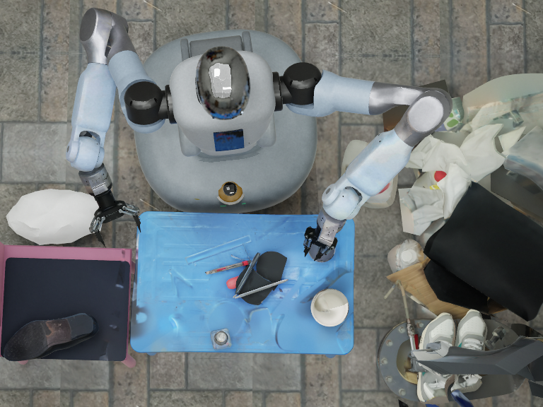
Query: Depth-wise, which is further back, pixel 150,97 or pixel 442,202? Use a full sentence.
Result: Between pixel 150,97 and pixel 442,202, the greater distance from the camera belongs to pixel 442,202.
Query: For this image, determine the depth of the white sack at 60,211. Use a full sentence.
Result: From the lens, the white sack at 60,211 is about 4.85m away.
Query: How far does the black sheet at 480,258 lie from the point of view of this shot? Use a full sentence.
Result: Measured from the camera, the black sheet at 480,258 is 4.70m away.
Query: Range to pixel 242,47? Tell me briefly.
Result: In camera coordinates, pixel 242,47 has a depth of 4.61m.
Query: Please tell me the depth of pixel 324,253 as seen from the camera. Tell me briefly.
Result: Measured from the camera, pixel 324,253 is 4.57m away.
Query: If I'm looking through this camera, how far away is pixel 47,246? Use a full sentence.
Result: The distance between the camera and pixel 47,246 comes out to 4.61m.
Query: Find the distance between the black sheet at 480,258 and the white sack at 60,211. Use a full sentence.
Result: A string stretched from the black sheet at 480,258 to the white sack at 60,211 would measure 1.29m.
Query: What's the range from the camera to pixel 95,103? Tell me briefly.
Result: The camera depth at pixel 95,103 is 4.28m.
